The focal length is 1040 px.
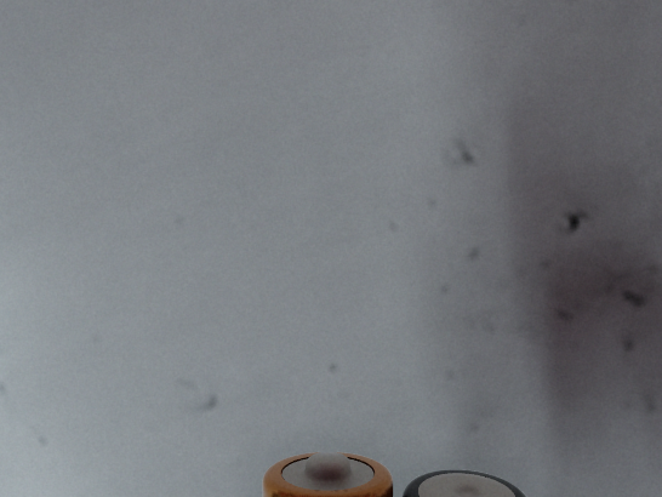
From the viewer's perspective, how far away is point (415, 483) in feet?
0.277

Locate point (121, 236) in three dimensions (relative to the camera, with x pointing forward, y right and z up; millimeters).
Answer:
(128, -25, 1)

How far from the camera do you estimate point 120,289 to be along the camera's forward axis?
13.0 centimetres

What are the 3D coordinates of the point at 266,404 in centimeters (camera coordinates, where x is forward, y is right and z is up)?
(13.2, -0.8, -2.0)

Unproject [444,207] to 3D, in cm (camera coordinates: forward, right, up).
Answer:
(12.4, 1.4, 0.5)

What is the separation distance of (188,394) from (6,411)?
0.023 meters

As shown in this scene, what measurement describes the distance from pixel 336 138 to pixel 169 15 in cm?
2.4

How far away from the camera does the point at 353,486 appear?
80mm

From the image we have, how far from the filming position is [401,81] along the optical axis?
4.77 inches

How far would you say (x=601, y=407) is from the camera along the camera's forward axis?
0.128 metres

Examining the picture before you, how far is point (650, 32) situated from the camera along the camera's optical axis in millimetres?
118

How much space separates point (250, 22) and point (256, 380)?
4.4cm

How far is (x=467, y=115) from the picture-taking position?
12.2 centimetres

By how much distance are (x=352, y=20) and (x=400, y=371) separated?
0.142 ft

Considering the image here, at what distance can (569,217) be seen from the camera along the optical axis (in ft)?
0.405

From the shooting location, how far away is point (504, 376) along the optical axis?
12.8 cm

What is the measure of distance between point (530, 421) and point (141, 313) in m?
0.050
